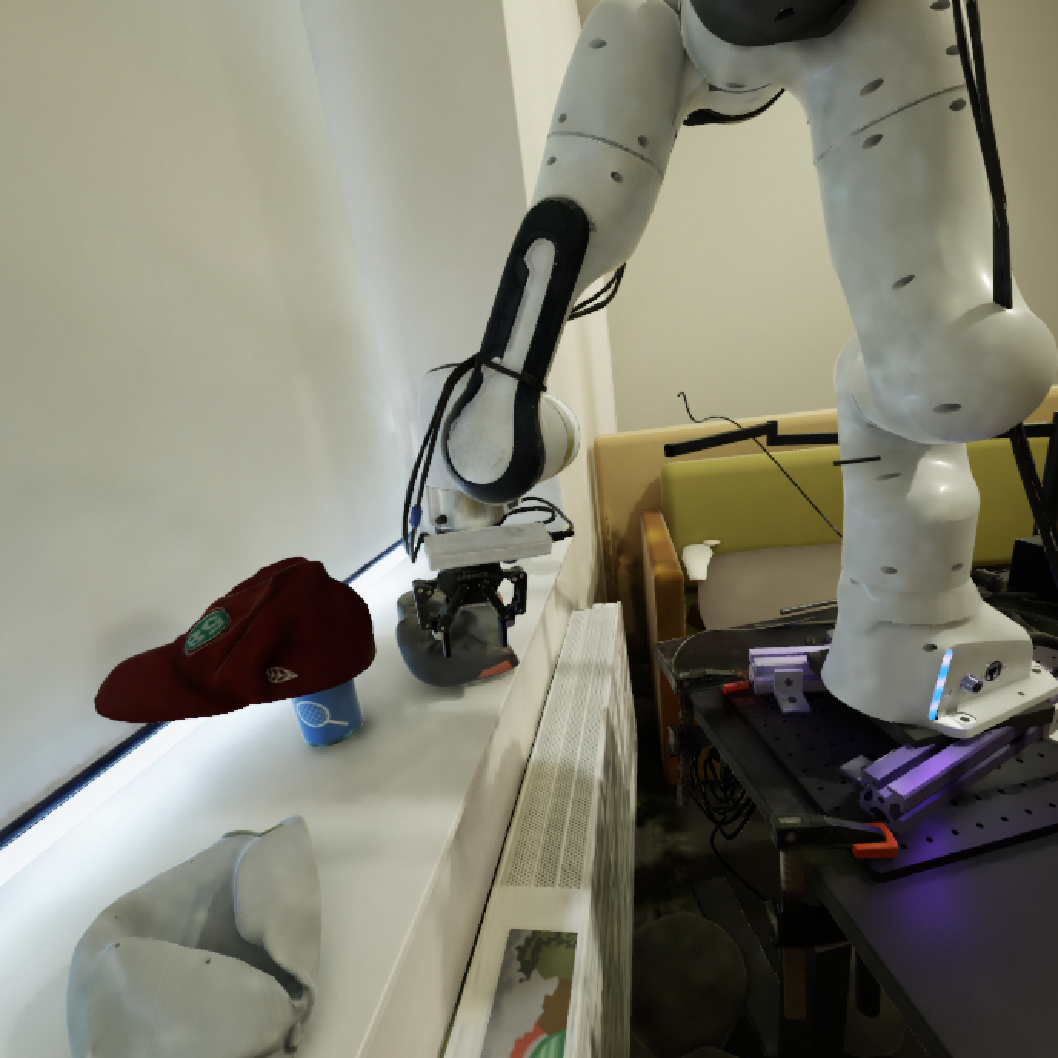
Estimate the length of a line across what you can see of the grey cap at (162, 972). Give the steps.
Physical span ≈ 17.1 cm
Edge pixels: (72, 956), (315, 1001)
Span in pixels = sqrt((315 - 72)^2 + (1001 - 956)^2) = 247 px
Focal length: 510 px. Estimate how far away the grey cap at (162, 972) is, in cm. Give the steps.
Distance from the camera = focal length * physical span / span in pixels = 510 * 17.1 / 247 = 35.3 cm
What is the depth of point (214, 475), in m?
0.767
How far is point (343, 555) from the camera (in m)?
1.073
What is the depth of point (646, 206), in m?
0.449
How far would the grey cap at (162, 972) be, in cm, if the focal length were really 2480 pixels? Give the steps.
Distance from the camera = focal length * physical span / span in pixels = 2480 * 17.1 / 247 = 171.7 cm
